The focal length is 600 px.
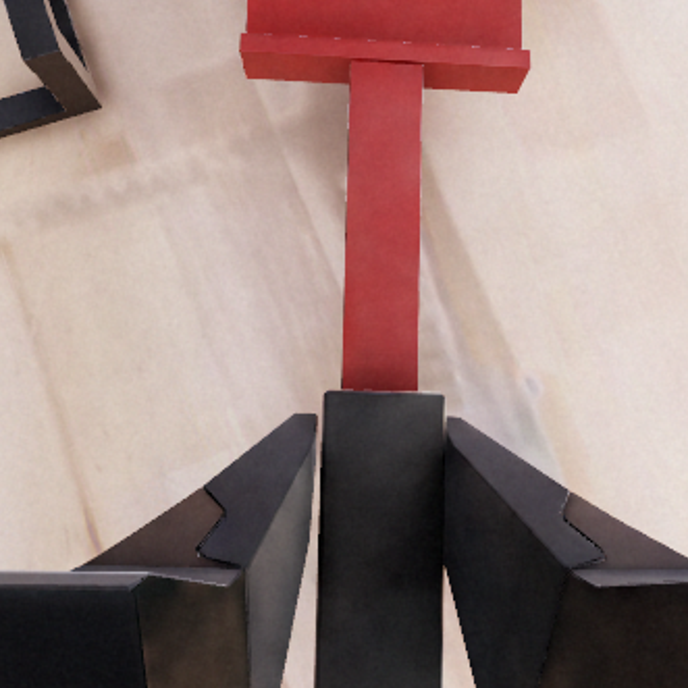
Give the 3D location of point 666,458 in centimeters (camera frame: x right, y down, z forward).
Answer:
(10.0, 3.6, 18.0)

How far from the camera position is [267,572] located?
0.064 metres

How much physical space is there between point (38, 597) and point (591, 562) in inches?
1.91

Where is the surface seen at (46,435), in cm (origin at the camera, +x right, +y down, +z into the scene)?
(-8.7, 2.8, 17.9)

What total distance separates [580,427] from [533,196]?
75mm

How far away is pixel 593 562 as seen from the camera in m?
0.057

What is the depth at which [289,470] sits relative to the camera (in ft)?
0.259

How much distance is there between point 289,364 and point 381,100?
8.8 cm

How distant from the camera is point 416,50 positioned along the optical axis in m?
0.117

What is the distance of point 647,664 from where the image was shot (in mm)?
43

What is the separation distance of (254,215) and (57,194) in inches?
2.38

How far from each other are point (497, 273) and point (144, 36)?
5.34 inches

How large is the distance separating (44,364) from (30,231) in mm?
41

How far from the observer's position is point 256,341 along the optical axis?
0.604ft

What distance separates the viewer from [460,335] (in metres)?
0.185

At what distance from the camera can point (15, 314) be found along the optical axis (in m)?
0.185

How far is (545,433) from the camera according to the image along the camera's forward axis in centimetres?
18.0

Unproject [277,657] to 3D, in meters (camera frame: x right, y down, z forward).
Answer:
(-0.008, 0.040, 0.075)
